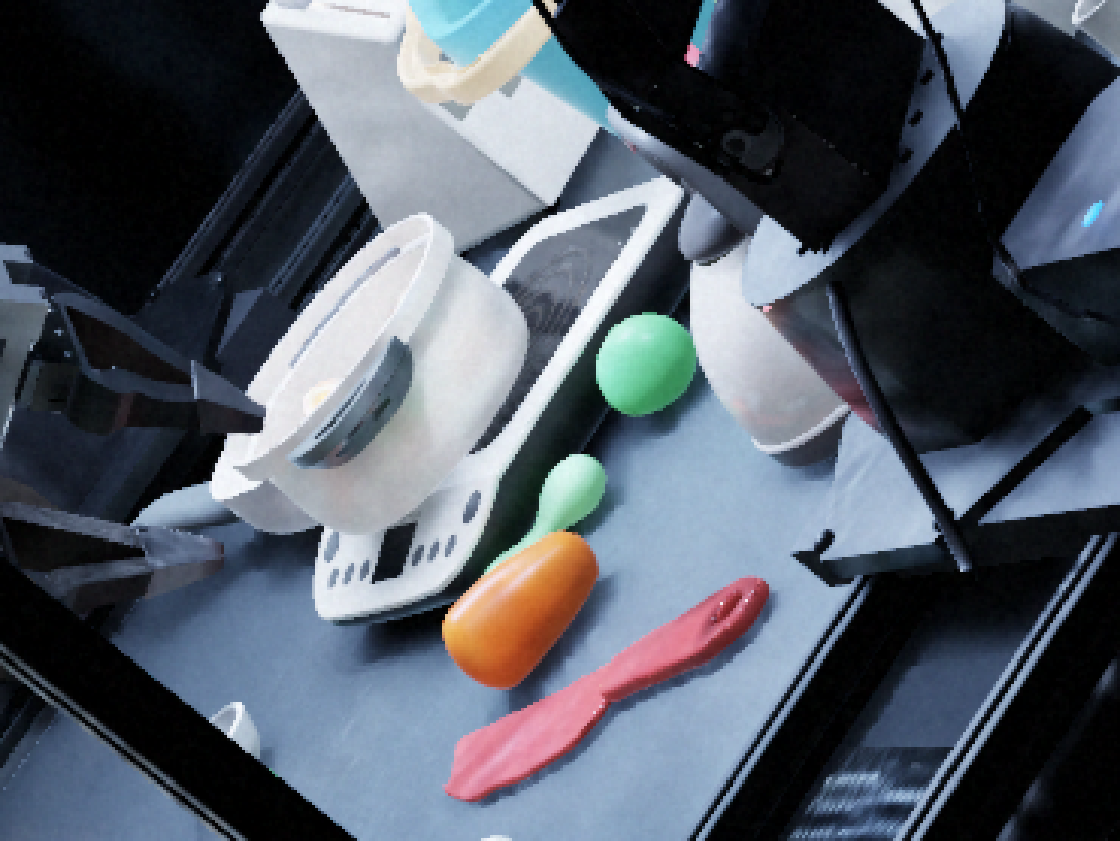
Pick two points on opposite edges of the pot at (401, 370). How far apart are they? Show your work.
Real size: about 10.6 cm
Edge pixels: (288, 498), (478, 271)
Size in the image = sqrt((478 - 288)^2 + (498 - 271)^2) = 296 px
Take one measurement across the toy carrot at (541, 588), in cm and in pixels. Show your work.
Real size: about 6.1 cm
Edge pixels: (461, 668), (587, 543)
Size in the image = sqrt((587 - 461)^2 + (668 - 543)^2) = 177 px
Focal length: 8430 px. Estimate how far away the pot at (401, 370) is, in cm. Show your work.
Distance = focal length * real size / size in the image = 8430 * 10.6 / 296 = 301.9 cm
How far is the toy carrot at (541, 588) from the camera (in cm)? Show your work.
Distance = focal length * real size / size in the image = 8430 * 6.1 / 177 = 290.5 cm
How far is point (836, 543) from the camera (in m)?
2.619
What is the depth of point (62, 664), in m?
2.335
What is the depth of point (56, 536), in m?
2.825
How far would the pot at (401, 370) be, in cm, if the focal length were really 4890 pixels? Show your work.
Distance = focal length * real size / size in the image = 4890 * 10.6 / 296 = 175.1 cm
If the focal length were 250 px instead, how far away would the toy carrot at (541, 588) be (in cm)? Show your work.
Distance = focal length * real size / size in the image = 250 * 6.1 / 177 = 8.6 cm
